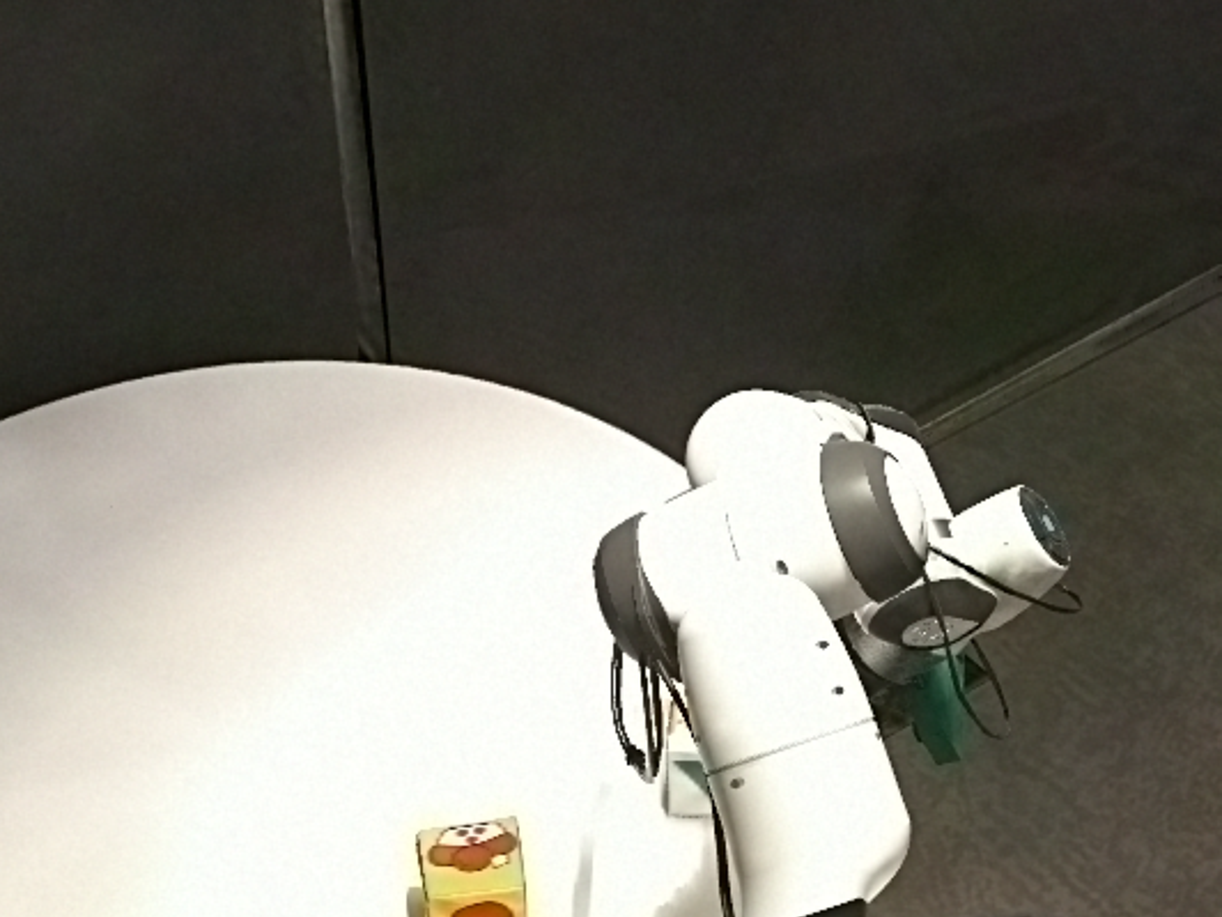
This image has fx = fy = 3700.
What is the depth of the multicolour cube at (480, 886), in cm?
284.6
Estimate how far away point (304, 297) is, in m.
3.69
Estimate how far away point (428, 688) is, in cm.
313.0
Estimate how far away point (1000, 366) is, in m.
4.47
